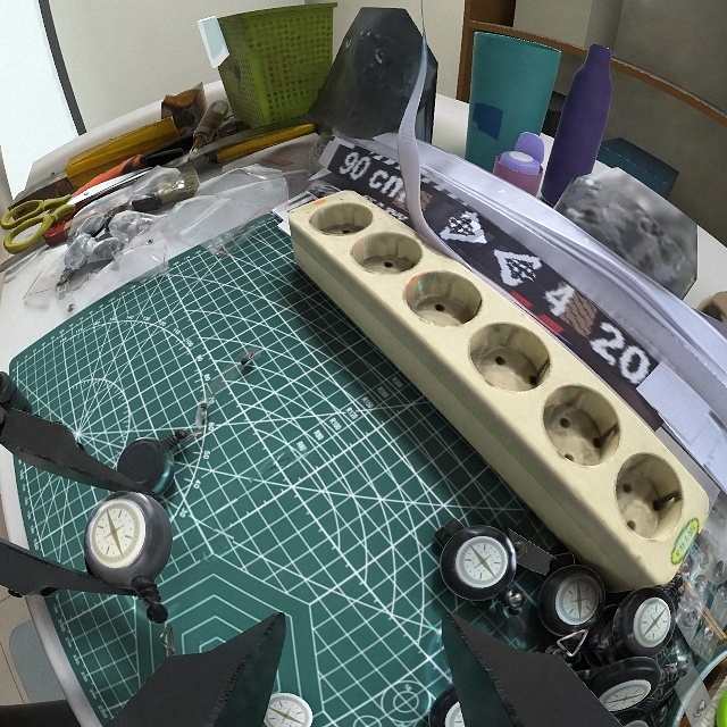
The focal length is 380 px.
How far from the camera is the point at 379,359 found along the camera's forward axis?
0.211m

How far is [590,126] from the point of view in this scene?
23.8 cm

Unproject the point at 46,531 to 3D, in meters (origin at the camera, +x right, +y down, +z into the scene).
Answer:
(-0.179, 0.095, 0.145)

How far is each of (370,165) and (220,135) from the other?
306 mm

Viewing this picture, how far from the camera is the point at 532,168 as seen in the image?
242mm

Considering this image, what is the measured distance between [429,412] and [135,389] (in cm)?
17.3

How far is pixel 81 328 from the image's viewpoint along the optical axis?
23.1 centimetres

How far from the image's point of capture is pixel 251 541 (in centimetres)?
15.3

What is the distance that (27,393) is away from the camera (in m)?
0.197

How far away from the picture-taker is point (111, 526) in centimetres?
8.8

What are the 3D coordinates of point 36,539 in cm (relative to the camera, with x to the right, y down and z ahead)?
(-18.6, 10.0, 14.2)

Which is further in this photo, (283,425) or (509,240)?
(509,240)

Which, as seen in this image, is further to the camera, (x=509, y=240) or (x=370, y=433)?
(x=509, y=240)

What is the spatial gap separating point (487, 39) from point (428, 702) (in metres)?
0.422

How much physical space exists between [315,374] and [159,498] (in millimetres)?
107

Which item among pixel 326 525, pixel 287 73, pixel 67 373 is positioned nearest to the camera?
pixel 326 525

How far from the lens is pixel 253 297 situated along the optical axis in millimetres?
242
